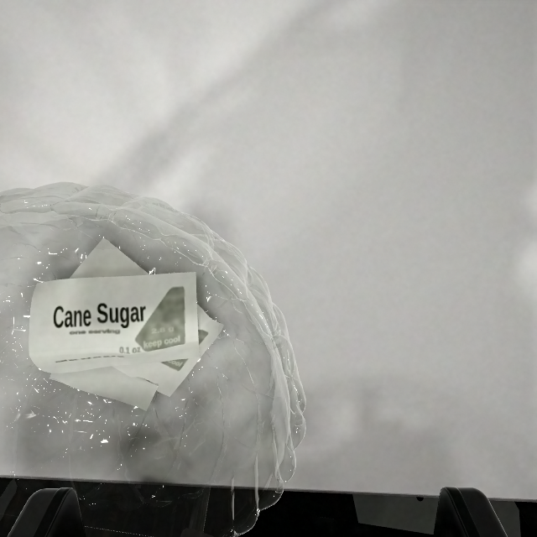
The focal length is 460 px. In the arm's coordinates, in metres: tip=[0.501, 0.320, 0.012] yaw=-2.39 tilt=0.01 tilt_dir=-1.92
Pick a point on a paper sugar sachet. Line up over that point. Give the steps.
Paper sugar sachet: pixel (159, 329)
Where the gripper would land: (261, 323)
Gap right in the picture ≈ -0.036 m
Gap up in the picture ≈ -0.008 m
Picture right, in the arm's axes = (cos(yaw), sin(yaw)) = (cos(-2.39), sin(-2.39)) = (-0.731, -0.683)
Picture up, in the arm's axes = (-sin(yaw), cos(yaw)) = (0.683, -0.731)
Move = gap right × picture right + gap up × picture up = -0.036 × (-0.731, -0.683) + (-0.008) × (0.683, -0.731) = (0.021, 0.030) m
Target = tip + move = (0.501, 0.320) + (0.021, 0.030) = (0.522, 0.350) m
Length of the move = √(0.021² + 0.030²) = 0.037 m
Lined up before moving (within 0.02 m)? 0.037 ≥ 0.02, so no
